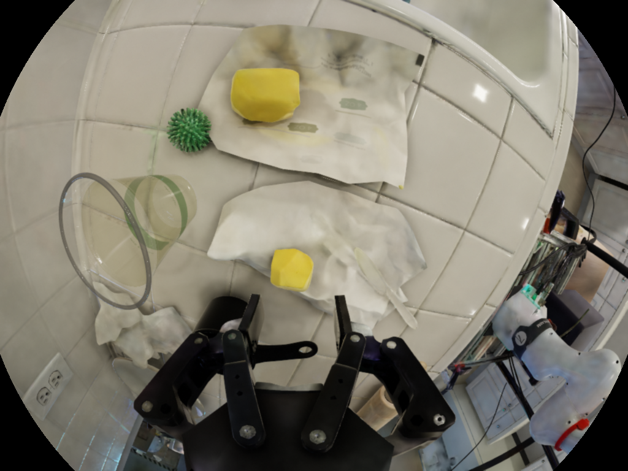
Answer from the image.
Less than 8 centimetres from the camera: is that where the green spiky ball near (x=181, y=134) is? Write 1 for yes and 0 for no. 0
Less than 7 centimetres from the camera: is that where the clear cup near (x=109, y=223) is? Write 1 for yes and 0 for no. 0
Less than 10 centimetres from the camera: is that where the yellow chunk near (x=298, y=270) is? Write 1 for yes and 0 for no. 0
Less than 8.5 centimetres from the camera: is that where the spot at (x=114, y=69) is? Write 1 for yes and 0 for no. 0
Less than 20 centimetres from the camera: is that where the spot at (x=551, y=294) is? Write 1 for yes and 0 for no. 0
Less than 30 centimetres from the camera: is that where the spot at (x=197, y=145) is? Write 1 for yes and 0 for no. 1
